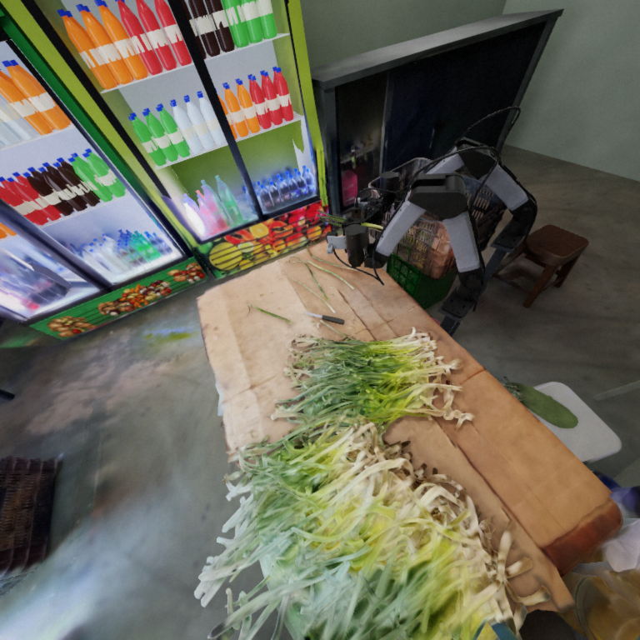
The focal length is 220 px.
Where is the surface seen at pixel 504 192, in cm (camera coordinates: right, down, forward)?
(65.4, -45.0, 78.7)

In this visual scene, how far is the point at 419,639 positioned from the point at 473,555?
167mm

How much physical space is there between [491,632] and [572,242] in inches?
77.61

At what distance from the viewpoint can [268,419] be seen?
697mm

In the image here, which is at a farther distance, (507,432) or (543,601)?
(507,432)

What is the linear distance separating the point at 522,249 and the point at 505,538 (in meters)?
1.759

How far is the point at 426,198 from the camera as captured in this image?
518 mm

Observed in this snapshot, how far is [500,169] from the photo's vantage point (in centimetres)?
73.8

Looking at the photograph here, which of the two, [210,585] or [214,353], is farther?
[214,353]

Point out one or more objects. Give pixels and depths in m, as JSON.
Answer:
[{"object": "brown stool", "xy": [542, 247], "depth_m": 1.448}]

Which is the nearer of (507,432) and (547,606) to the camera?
(547,606)

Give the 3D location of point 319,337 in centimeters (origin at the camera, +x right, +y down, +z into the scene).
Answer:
(-0.2, 6.5, 83.9)

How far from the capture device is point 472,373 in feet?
2.240

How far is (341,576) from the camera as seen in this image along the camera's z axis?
42.9cm

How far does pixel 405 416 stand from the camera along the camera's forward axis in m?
0.644

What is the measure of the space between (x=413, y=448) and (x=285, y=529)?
14.33 inches

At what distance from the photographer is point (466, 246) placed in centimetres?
60.7

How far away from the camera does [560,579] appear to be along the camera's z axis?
0.439 metres
